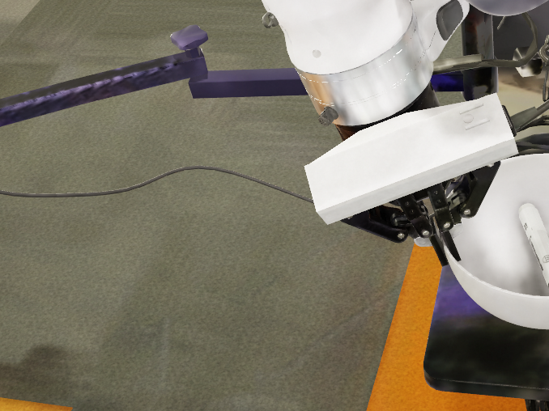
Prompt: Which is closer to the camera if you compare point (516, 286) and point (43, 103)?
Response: Point (516, 286)

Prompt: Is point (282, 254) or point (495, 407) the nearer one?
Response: Point (495, 407)

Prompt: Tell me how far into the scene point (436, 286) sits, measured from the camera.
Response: Roughly 228 cm

